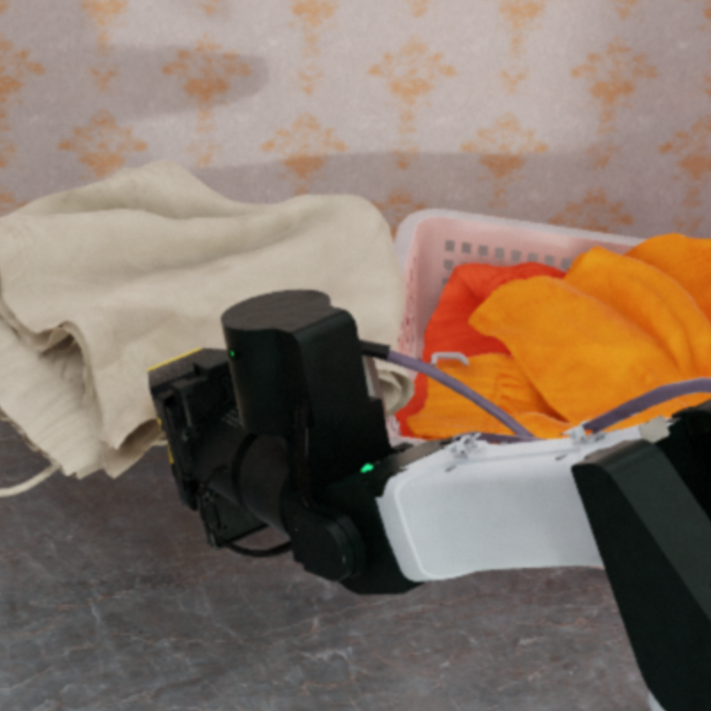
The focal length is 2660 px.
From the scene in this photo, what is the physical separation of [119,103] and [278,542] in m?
0.351

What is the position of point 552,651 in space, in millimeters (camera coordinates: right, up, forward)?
(122, -183, 1646)

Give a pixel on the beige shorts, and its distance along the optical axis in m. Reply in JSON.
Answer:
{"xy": [30, 352], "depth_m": 1.593}

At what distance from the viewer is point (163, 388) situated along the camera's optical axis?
1463 millimetres

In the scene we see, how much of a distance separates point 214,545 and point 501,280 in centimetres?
43.8

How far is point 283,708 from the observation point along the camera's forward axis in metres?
1.591

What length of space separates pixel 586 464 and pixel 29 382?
0.542 m

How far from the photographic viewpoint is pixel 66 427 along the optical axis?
1542 mm

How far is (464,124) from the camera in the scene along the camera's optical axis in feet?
6.227

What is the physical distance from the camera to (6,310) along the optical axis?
1618 millimetres

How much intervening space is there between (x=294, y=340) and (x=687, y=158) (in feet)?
2.261

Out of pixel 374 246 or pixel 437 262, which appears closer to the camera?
pixel 374 246

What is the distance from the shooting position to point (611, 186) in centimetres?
194.2

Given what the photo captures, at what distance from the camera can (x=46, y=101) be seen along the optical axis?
1855 millimetres

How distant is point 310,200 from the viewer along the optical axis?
1691mm

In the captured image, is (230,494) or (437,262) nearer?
(230,494)

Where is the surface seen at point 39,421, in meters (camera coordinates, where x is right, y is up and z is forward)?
(-0.184, -0.038, 1.544)

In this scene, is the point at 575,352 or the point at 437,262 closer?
the point at 575,352
